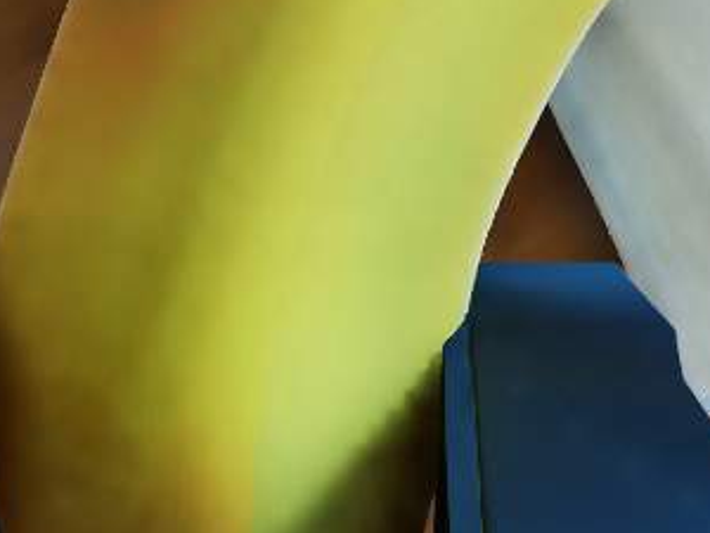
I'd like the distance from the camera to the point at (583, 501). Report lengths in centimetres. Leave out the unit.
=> 8.5
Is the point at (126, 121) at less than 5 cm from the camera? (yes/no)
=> no
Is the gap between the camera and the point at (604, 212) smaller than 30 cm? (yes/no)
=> yes
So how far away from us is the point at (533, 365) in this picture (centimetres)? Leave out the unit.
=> 9.4
